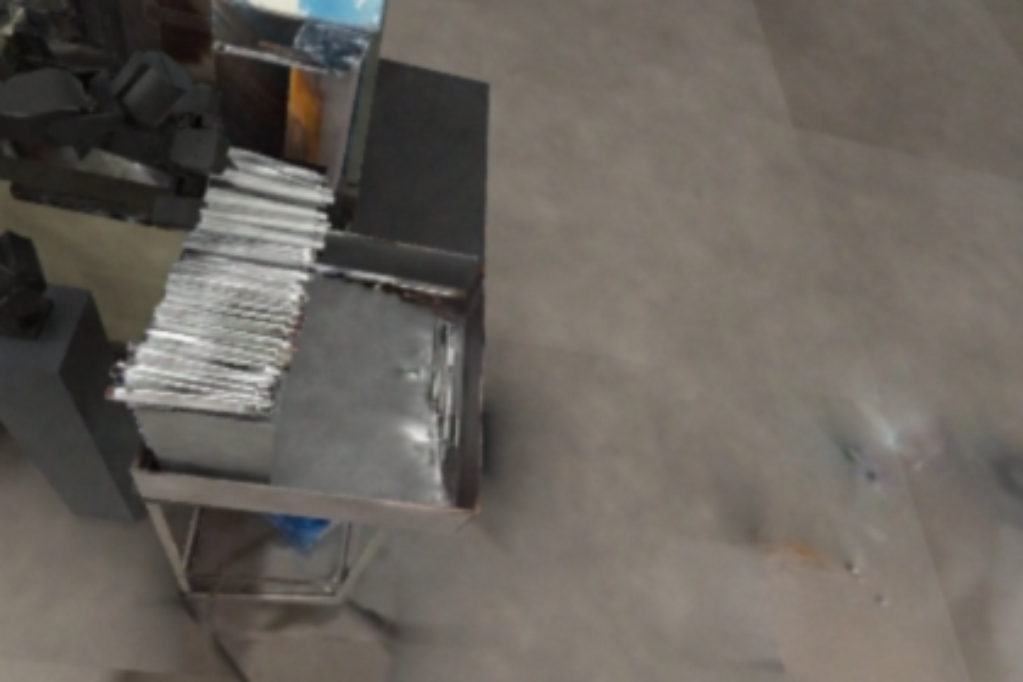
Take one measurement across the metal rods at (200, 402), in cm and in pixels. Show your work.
Real size ≈ 17.1 cm
Edge pixels: (104, 392), (272, 410)
Size in pixels = √((272 - 104)² + (410 - 392)²) = 169 px
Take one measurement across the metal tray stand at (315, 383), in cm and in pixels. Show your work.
Real size ≈ 46.1 cm
Edge pixels: (300, 516), (334, 231)
Size in pixels = √((334 - 300)² + (516 - 231)²) = 287 px
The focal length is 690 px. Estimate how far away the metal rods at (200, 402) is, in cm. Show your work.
Depth = focal length × real size / size in pixels = 690 × 17.1 / 169 = 69.8 cm
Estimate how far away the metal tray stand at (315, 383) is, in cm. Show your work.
Depth = focal length × real size / size in pixels = 690 × 46.1 / 287 = 110.8 cm
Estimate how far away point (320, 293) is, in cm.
119.0
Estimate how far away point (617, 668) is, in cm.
175.3
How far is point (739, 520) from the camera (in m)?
2.057
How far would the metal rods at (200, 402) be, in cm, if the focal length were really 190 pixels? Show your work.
Depth = focal length × real size / size in pixels = 190 × 17.1 / 169 = 19.2 cm
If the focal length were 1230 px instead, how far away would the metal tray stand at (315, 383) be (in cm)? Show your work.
Depth = focal length × real size / size in pixels = 1230 × 46.1 / 287 = 197.6 cm
